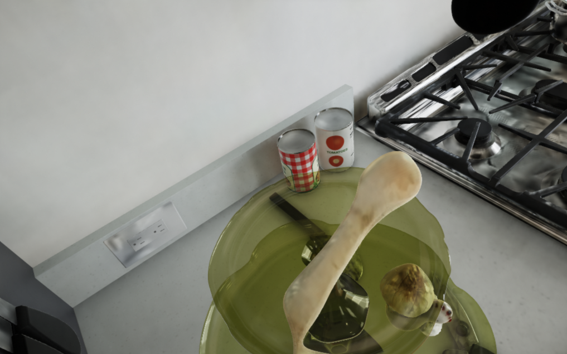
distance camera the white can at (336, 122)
68.4 cm

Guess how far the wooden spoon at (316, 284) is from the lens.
31.1 cm

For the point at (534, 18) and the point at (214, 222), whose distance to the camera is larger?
the point at (534, 18)

